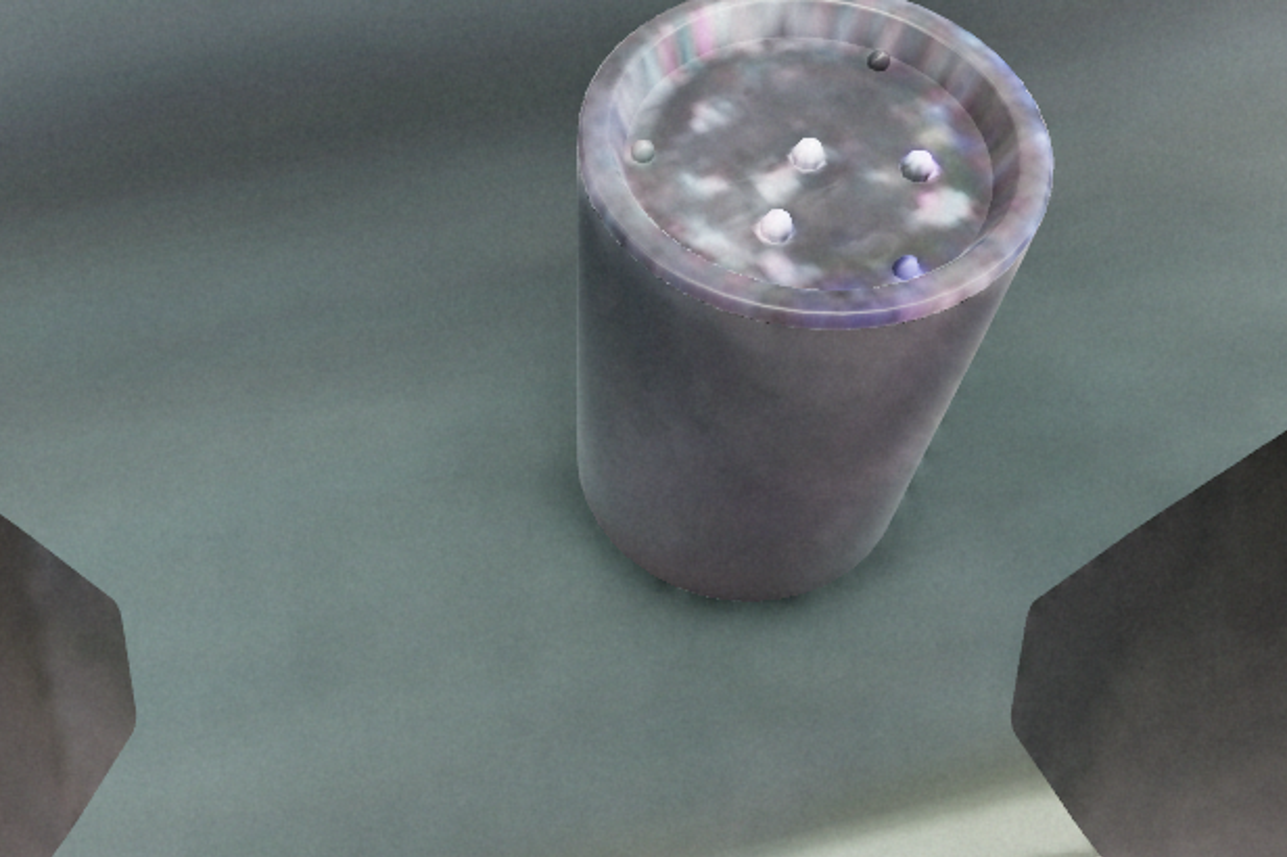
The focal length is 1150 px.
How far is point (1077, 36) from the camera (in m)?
0.331
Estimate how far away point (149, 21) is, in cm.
34.0
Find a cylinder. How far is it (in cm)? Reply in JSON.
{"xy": [843, 245], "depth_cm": 17.2}
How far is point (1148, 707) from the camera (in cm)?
7.5
